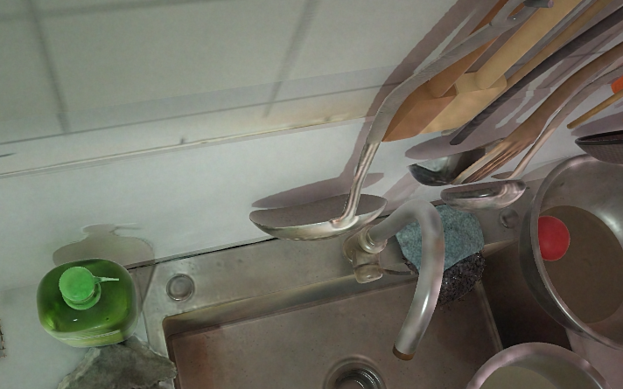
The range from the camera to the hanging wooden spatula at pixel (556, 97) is 0.52 metres.
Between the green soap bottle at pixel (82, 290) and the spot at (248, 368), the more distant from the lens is the spot at (248, 368).
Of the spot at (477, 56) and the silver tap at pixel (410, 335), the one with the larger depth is the silver tap at pixel (410, 335).
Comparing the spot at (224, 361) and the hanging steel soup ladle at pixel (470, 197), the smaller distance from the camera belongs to the hanging steel soup ladle at pixel (470, 197).
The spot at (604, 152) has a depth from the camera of 0.77 metres.
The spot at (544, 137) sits 0.60 metres from the camera.
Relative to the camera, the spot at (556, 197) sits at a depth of 1.06 metres.
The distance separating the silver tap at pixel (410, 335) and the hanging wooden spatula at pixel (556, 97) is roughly 0.29 metres.
